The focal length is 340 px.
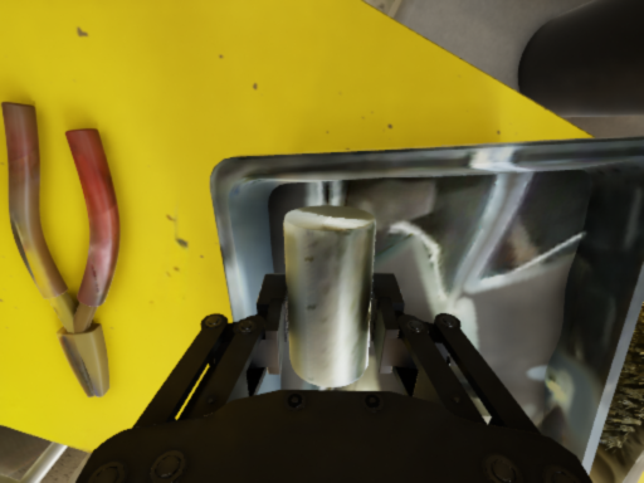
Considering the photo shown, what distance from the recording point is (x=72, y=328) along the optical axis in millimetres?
230

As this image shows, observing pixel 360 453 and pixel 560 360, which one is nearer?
pixel 360 453

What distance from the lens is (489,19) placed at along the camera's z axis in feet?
1.47

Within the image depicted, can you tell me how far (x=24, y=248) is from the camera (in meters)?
0.21

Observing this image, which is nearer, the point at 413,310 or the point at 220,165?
the point at 220,165

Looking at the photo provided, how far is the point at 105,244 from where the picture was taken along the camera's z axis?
0.681ft

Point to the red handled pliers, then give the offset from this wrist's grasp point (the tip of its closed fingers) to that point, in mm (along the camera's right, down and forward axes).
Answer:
[93,381], offset (-165, 83, 117)

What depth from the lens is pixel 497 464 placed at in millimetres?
62

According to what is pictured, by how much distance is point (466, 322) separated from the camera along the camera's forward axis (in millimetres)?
162

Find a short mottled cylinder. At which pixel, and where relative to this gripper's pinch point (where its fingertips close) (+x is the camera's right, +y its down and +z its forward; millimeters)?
[315,279], offset (-5, -5, -25)

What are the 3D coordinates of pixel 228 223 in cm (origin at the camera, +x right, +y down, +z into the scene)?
(-3.4, -0.7, 12.4)

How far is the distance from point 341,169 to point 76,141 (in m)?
0.16

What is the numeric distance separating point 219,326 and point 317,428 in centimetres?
4.3

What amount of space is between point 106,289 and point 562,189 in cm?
25.9

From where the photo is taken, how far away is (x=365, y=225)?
3.96 inches

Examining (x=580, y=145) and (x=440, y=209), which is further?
(x=440, y=209)

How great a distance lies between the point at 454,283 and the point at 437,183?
4.7 cm

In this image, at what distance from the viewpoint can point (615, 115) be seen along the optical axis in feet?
1.23

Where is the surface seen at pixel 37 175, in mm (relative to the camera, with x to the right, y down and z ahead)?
(-167, -39, 200)
